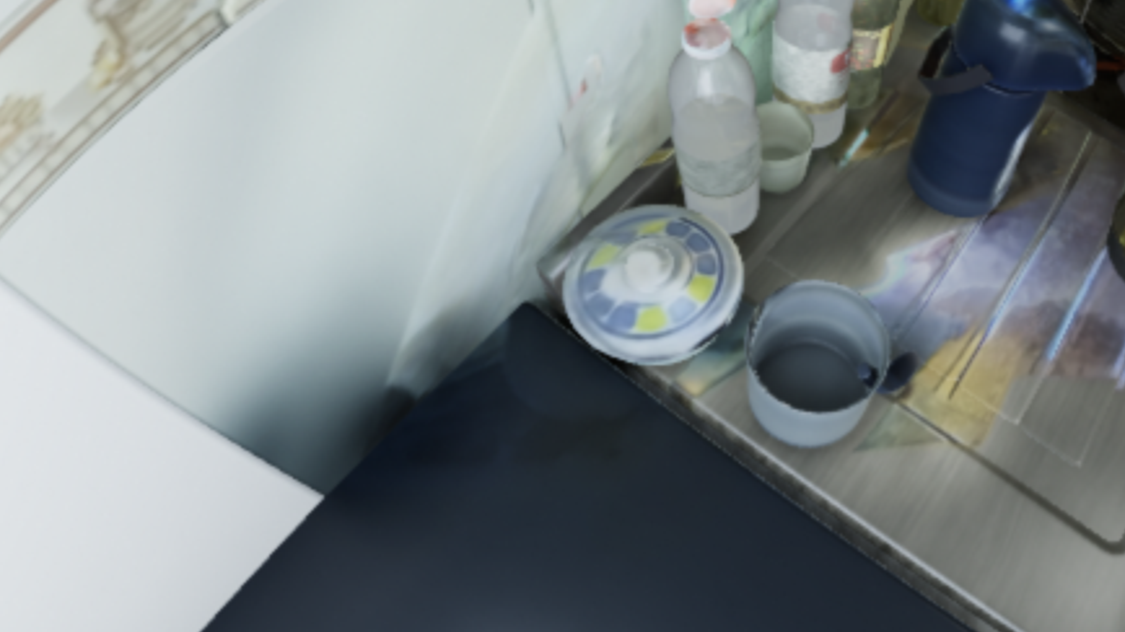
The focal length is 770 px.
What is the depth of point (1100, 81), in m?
1.084
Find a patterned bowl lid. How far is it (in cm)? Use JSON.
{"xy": [649, 306], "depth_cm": 65.2}
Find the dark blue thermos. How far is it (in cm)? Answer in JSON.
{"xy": [994, 91], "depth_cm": 62.6}
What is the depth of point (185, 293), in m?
0.394
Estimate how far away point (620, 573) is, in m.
0.597
